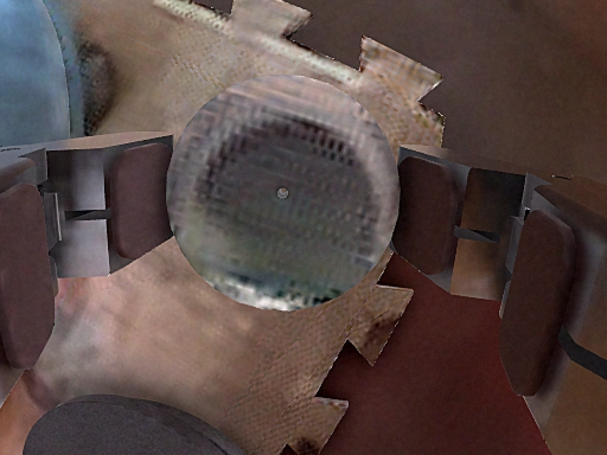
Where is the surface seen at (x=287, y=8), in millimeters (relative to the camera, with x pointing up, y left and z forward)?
(106, 7, 206)

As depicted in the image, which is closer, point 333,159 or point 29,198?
point 29,198

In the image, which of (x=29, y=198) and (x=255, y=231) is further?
(x=255, y=231)

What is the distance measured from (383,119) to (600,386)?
167 millimetres

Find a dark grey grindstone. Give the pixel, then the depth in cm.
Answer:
[50, 450], 20.7 cm

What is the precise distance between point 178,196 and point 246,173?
0.020 metres

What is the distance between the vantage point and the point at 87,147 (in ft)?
0.336

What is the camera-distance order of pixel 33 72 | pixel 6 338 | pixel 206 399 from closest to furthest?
pixel 6 338
pixel 33 72
pixel 206 399

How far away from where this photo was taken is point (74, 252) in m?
0.106

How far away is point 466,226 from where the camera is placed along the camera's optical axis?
0.355ft

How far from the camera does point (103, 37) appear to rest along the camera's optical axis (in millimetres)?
219

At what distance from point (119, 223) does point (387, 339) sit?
13.9cm

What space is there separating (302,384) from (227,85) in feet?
0.484

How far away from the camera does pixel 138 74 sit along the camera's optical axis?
217 mm

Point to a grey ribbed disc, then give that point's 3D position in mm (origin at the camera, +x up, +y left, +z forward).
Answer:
(331, 149), at (22, -8, 127)

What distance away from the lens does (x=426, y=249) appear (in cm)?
12.0

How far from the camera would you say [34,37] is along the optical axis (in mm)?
181

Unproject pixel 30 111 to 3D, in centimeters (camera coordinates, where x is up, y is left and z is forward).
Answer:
(5.2, 12.0, 17.4)

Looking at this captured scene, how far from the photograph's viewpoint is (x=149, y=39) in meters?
0.215
